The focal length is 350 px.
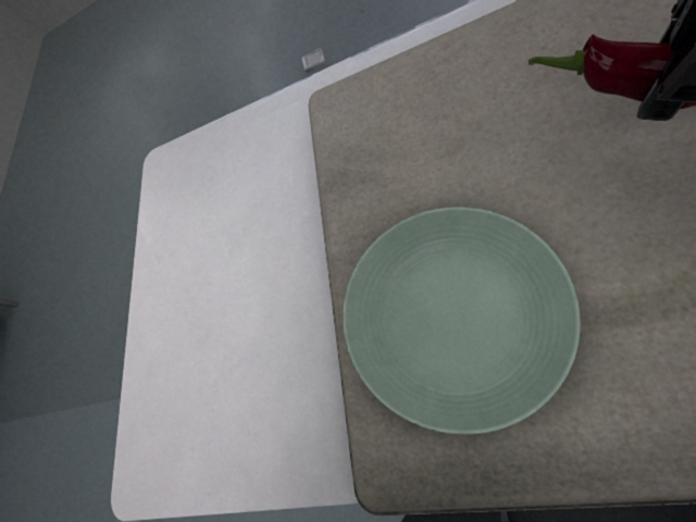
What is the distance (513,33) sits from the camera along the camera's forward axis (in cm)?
40.0

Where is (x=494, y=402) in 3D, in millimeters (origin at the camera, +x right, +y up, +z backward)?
(117, -114, -280)

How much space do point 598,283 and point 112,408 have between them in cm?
182.5

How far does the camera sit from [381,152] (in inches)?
16.45

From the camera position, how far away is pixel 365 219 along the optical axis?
39.8 centimetres

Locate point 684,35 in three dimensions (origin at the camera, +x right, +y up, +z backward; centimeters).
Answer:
(19.8, 13.3, -20.6)

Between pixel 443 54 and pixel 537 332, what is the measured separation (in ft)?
1.126

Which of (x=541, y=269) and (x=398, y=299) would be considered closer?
(x=541, y=269)

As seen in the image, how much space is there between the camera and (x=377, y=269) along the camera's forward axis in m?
0.353

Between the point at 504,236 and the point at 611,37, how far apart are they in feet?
0.806

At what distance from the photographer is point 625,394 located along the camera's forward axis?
0.874ft

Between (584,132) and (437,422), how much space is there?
303 millimetres

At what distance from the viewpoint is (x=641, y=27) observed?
348 millimetres

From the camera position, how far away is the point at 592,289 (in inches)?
11.62

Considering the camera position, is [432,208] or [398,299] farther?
[432,208]

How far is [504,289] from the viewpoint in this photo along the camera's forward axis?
0.315 meters
